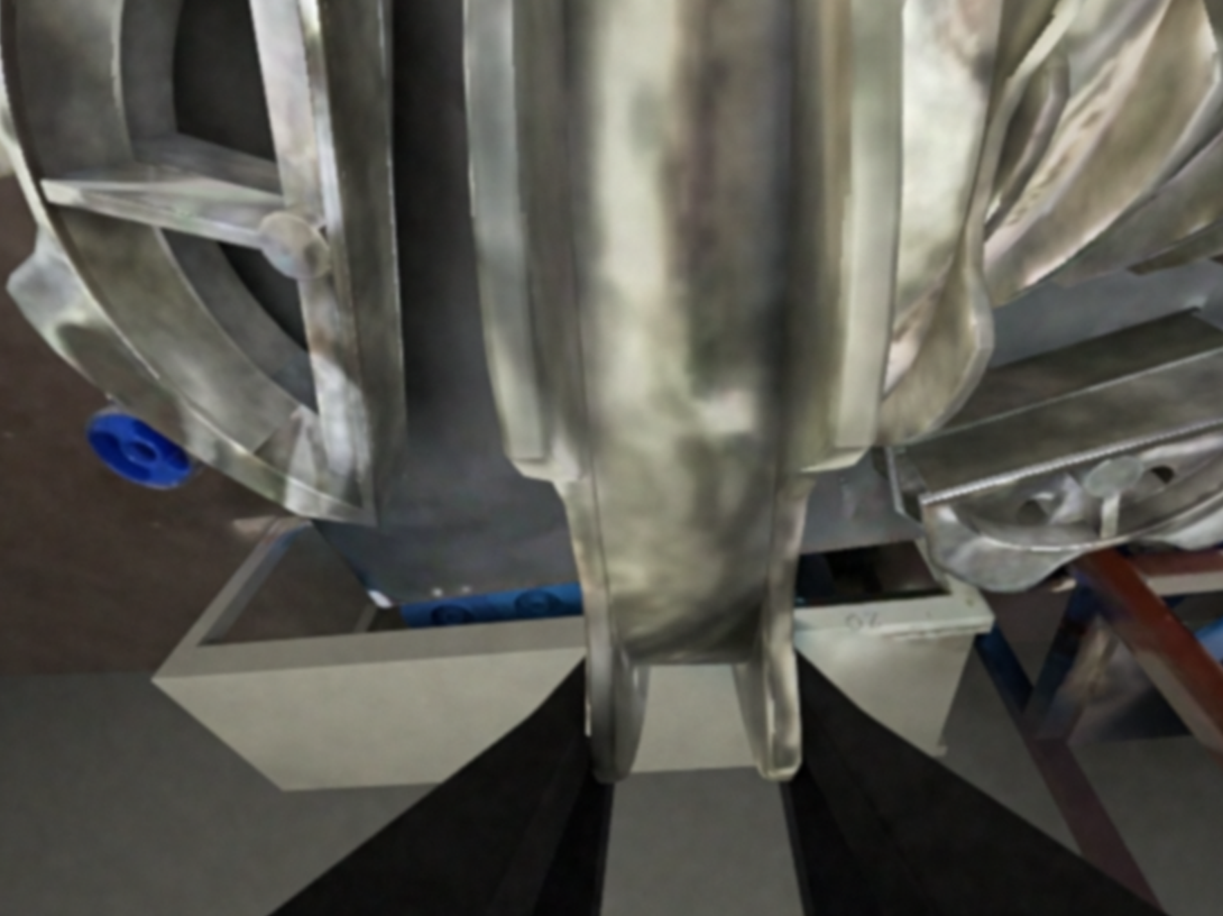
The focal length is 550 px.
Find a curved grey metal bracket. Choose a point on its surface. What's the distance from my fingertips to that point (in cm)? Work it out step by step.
Where the fingertips would meet: pixel (692, 662), depth ≈ 11.3 cm
Curved grey metal bracket: pixel (670, 323), depth ≈ 5.8 cm
Forward = object depth - fingertip depth = 5.8 - 11.3 = -5.5 cm
Right of the fingertips ≈ -0.6 cm
Down from the fingertips ≈ -5.6 cm
Distance = √(forward² + right² + down²) = √((-5.5)² + (-0.6)² + (-5.6)²) = 7.9 cm
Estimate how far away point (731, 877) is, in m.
1.371
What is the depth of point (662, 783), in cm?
155.5
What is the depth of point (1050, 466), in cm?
16.9
